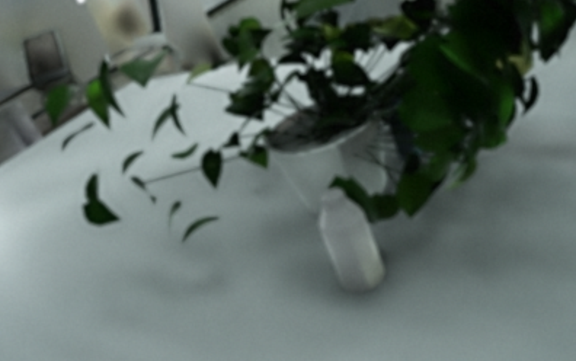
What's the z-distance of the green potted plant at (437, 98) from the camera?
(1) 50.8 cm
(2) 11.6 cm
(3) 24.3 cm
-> 1
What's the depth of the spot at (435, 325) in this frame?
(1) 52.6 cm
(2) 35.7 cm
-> 1
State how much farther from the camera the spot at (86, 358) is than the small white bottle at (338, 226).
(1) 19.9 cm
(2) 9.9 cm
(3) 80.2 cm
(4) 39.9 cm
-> 2
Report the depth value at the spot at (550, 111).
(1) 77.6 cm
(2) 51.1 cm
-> 1
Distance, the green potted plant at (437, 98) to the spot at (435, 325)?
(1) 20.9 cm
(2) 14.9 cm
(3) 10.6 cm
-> 1
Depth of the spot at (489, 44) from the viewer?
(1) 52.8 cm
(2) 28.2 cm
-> 1
